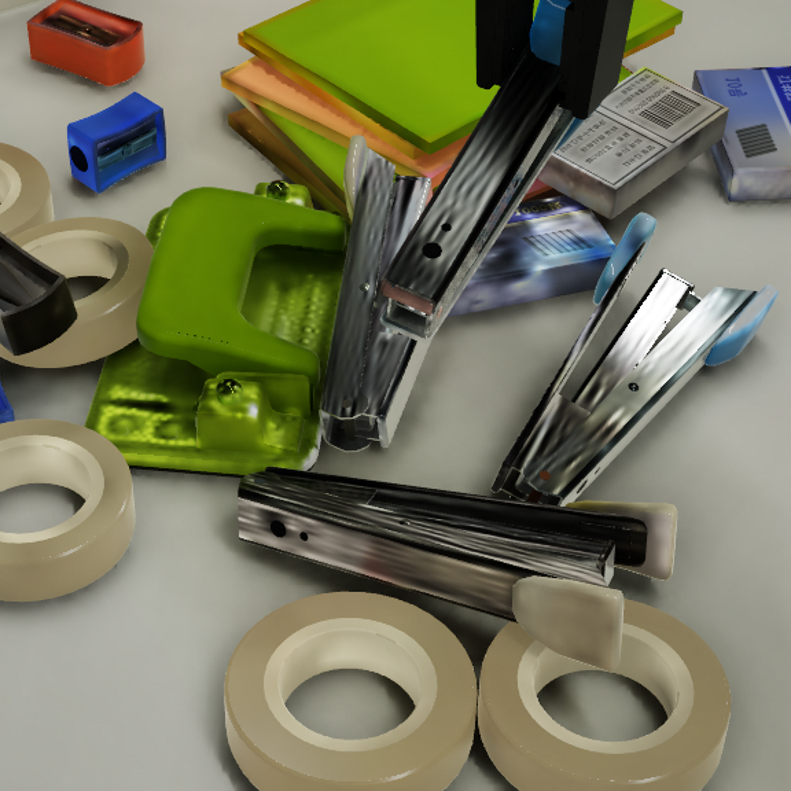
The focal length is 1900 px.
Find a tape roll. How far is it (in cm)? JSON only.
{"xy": [381, 640], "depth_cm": 38.9}
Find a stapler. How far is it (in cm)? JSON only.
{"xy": [456, 217], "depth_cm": 39.4}
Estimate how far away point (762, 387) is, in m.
0.463
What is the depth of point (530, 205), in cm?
50.3
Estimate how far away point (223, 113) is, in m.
0.559
